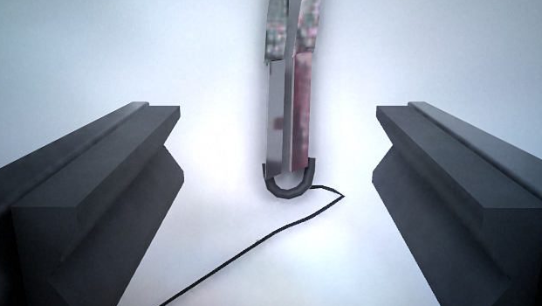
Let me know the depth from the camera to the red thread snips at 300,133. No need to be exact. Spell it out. eighteen centimetres
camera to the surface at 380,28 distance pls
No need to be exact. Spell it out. eighteen centimetres
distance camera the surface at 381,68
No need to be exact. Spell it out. eighteen centimetres
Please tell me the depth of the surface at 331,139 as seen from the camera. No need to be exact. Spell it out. nineteen centimetres
